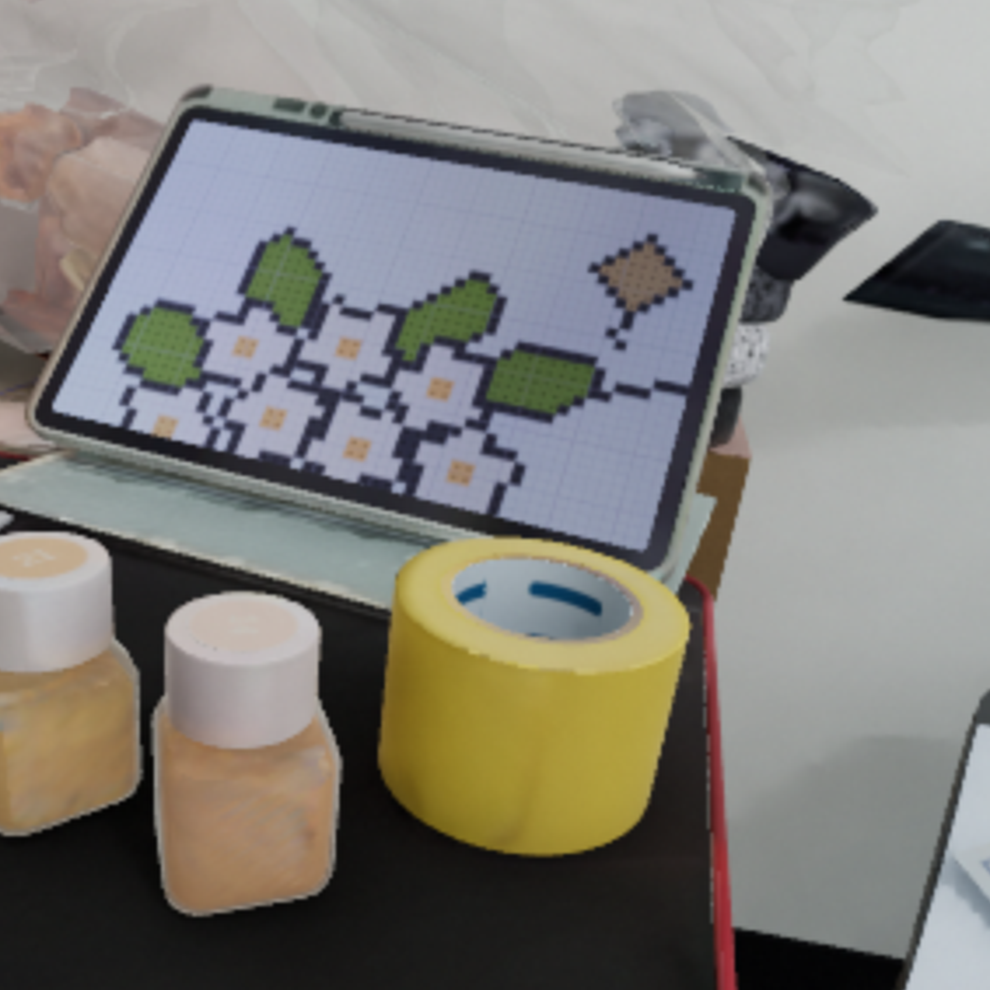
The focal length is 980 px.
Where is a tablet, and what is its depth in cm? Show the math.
Location: (474, 341)
Opposite edges: (70, 311), (716, 413)
Apparent span = √((716 − 70)² + (413 − 311)²) = 654 px
Actual span ≈ 25.8 cm
Distance from the camera = focal length × actual span / apparent span = 980 × 25.8 / 654 = 38.7 cm
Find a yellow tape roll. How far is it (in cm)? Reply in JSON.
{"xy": [512, 715], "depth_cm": 20.1}
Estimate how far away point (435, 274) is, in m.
0.381
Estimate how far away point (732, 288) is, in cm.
36.4
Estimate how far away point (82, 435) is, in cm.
37.3
